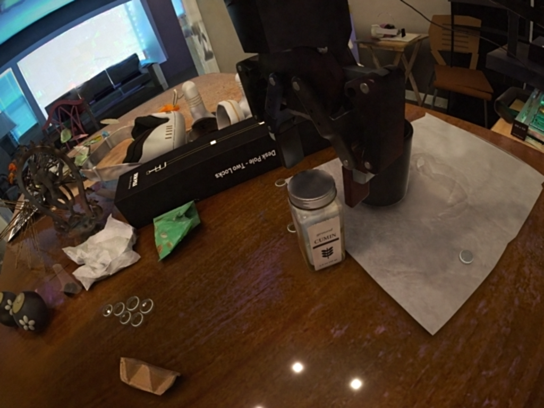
Please check if the bottle lid at (322, 183)'s width goes beyond 70 millimetres. No
The bottle lid at (322, 183) is how far from the camera in mm? Around 228 millimetres
Who's farther from the camera here, the dark ornament at (78, 227) or the bottle at (318, 254)? The dark ornament
